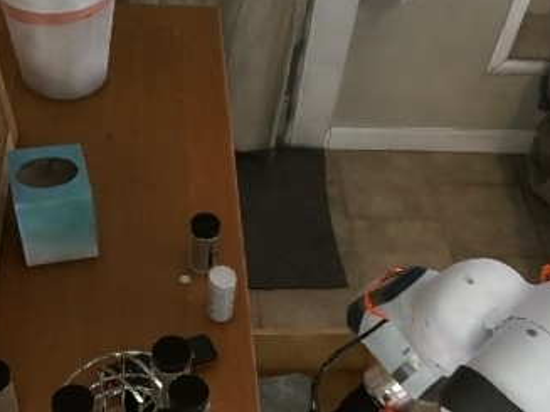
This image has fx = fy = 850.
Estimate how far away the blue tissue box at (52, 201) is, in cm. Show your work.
Real size ≈ 16.9 cm
Edges: (44, 146), (62, 260)
Apparent size = √((62 − 44)² + (260 − 146)²) = 115 px
Distance from the camera = focal length × real size ÷ apparent size = 850 × 16.9 ÷ 115 = 124.9 cm
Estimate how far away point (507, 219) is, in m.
2.703
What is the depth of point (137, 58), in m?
1.617
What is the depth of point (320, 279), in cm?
246.8
